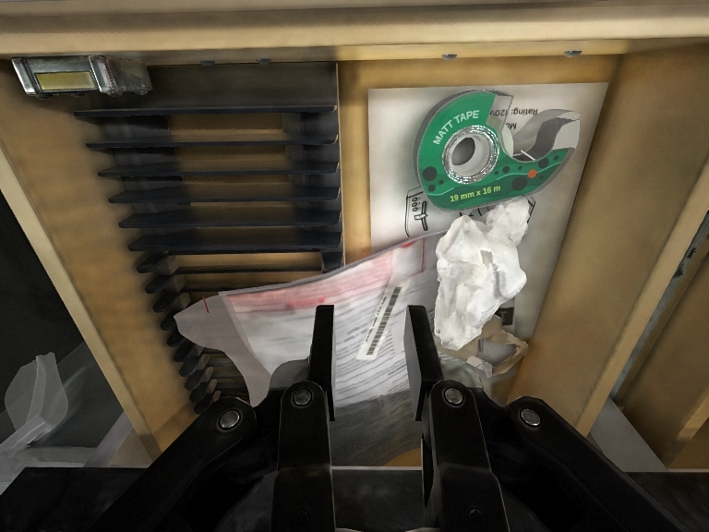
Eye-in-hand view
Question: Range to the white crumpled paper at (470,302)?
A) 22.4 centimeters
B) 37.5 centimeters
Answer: A

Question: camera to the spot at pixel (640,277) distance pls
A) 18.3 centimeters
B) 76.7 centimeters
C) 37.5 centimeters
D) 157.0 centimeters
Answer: A

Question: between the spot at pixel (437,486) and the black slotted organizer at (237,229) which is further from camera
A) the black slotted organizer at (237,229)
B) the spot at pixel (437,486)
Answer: A

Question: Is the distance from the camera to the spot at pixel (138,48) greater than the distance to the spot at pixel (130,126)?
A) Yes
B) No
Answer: B

